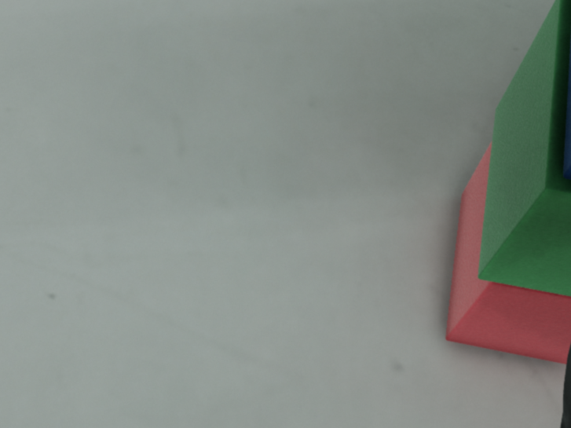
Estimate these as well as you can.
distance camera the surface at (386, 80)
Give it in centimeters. 30.4 cm
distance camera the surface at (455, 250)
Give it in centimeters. 27.9 cm
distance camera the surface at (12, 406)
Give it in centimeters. 24.8 cm
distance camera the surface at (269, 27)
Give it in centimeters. 31.0 cm
